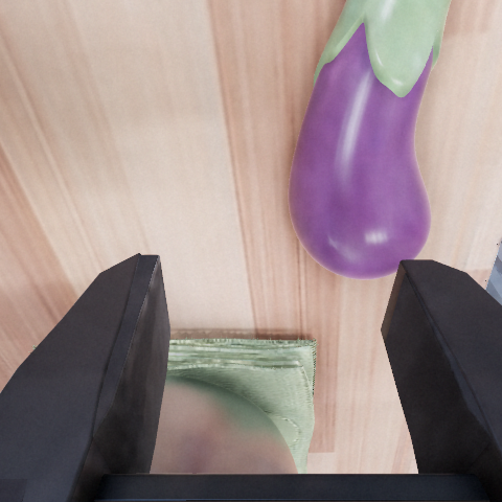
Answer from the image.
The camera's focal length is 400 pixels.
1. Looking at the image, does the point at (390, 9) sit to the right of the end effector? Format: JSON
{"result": true}
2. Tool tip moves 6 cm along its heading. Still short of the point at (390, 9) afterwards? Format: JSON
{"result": false}
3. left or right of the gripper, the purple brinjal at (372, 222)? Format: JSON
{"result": "right"}
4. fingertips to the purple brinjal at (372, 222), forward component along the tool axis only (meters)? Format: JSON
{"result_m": 0.020}
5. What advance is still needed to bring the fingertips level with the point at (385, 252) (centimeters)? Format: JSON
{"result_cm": 1.9}
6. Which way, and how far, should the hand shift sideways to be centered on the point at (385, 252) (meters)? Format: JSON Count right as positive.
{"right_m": 0.027}
